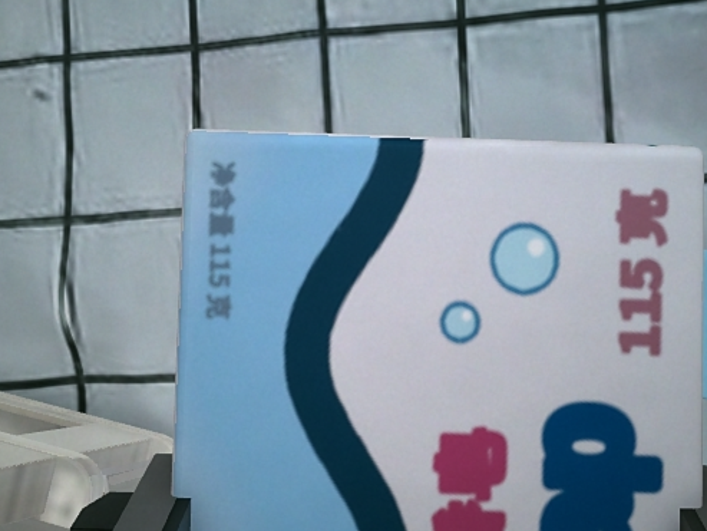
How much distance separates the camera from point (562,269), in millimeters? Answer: 137 millimetres or so.
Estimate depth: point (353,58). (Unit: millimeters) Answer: Maybe 349 millimetres.
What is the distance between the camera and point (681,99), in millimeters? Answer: Estimated at 330 millimetres.
